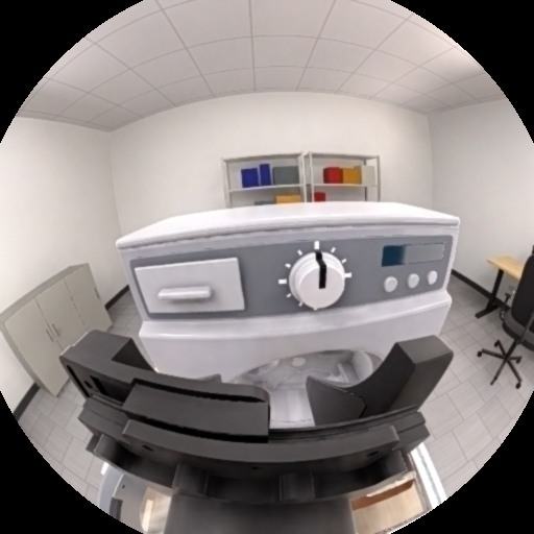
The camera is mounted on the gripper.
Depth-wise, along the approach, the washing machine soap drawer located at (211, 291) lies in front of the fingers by 1.6 inches.
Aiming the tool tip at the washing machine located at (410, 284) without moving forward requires 5.8 inches to the right and 2.3 inches up.
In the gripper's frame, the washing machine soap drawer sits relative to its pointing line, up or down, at 2.3 inches up.
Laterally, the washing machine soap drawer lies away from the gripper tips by 1.7 inches to the left.
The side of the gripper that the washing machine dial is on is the right.
